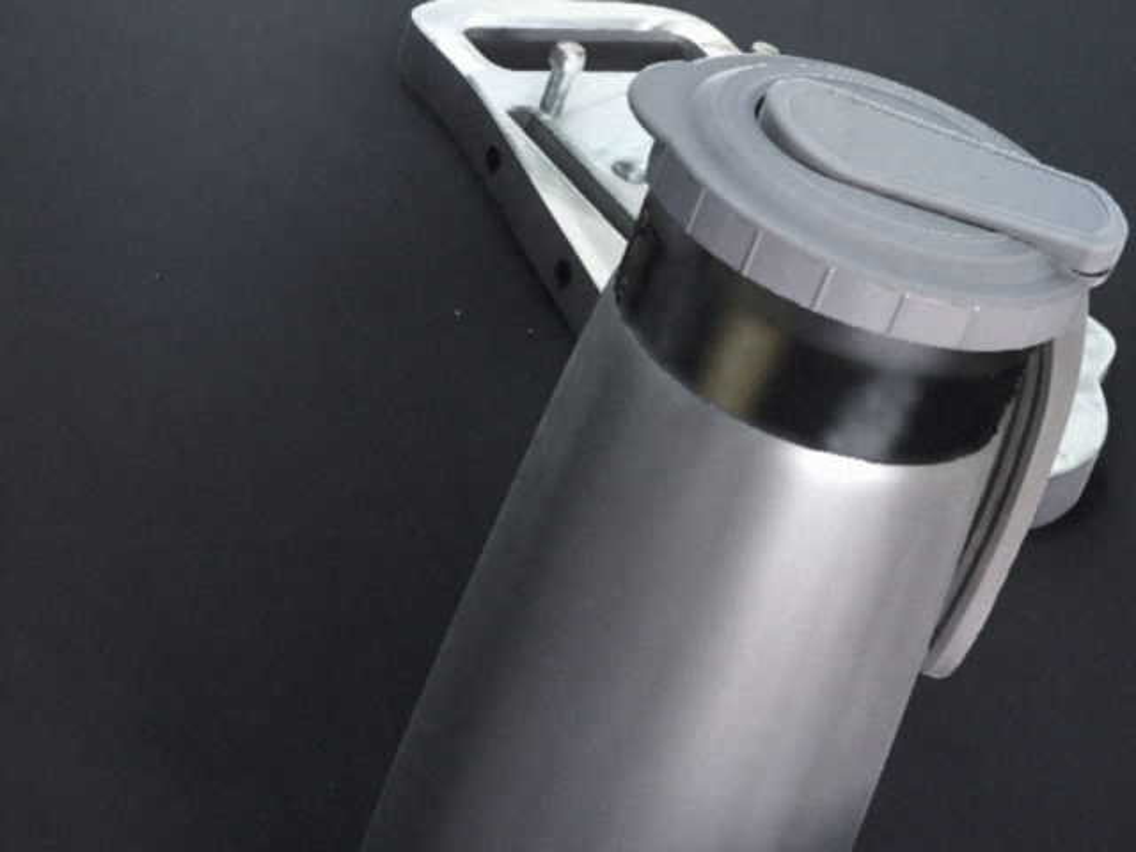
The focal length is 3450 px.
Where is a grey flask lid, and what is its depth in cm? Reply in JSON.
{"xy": [980, 272], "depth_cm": 60.8}
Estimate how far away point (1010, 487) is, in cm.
71.9
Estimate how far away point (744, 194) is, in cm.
60.7
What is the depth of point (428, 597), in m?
0.897
